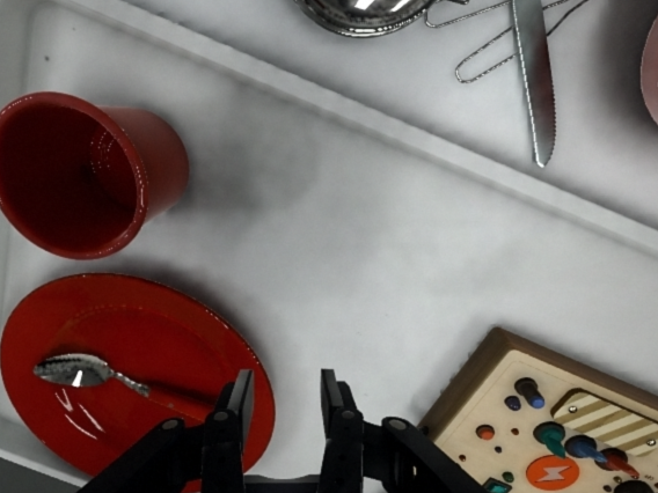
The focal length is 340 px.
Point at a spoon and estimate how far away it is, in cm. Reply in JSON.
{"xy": [93, 366], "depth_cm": 32.7}
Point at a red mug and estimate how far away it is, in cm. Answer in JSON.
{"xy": [103, 171], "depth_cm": 26.2}
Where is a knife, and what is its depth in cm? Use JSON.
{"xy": [528, 23], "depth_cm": 20.8}
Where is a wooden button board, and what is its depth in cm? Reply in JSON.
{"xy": [606, 472], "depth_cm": 27.7}
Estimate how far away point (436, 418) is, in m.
0.294
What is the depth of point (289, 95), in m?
0.217
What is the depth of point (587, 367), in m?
0.274
